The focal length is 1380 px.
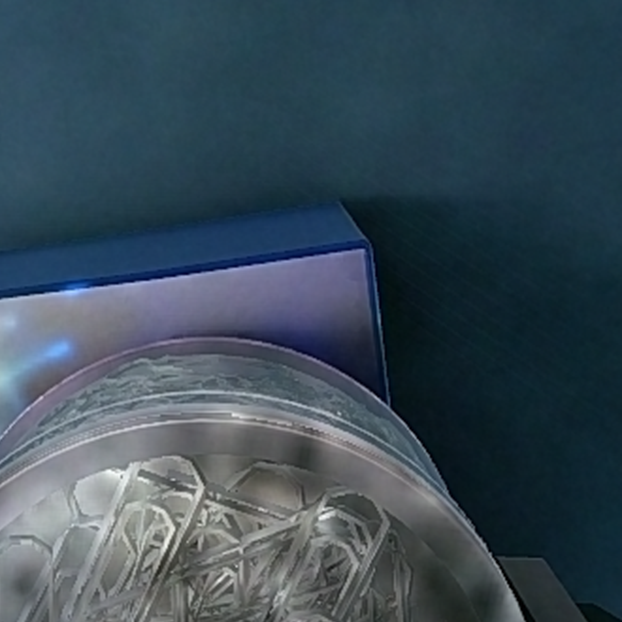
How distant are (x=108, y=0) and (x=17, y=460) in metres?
0.084

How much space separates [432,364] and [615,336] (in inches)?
1.01

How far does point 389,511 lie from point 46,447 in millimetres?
30

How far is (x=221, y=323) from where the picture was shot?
0.499ft

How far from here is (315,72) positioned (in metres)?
0.185

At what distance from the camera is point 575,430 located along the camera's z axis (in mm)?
197

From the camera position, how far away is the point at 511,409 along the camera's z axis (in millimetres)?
196

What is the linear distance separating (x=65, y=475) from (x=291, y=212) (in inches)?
2.97

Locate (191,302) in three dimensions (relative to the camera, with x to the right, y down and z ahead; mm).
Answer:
(-13, -1, 151)

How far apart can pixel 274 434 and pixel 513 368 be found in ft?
0.279

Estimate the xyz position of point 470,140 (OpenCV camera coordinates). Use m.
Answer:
(0.022, -0.023, 0.189)

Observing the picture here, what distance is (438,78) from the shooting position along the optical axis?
187 millimetres

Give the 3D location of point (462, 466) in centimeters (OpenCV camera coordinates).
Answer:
(2.1, 2.2, 19.7)

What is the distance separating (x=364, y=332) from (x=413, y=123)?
0.147ft

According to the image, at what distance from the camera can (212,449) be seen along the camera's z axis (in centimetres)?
11.6

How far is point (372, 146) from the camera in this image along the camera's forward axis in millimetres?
188

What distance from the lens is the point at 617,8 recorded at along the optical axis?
0.187 m

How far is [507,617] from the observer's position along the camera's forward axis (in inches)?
4.75
